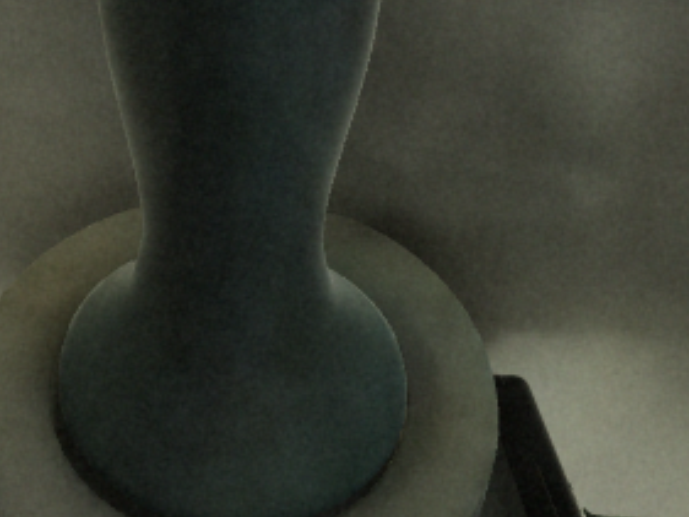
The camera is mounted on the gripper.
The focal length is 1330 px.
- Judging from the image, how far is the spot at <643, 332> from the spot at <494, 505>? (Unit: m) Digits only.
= 0.036
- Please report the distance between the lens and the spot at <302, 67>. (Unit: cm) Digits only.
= 10.1
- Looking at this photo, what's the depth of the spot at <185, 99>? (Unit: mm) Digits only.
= 104
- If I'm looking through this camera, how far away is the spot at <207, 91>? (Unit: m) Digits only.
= 0.102
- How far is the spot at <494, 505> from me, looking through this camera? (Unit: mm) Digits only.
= 157
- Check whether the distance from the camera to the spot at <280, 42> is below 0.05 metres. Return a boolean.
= false
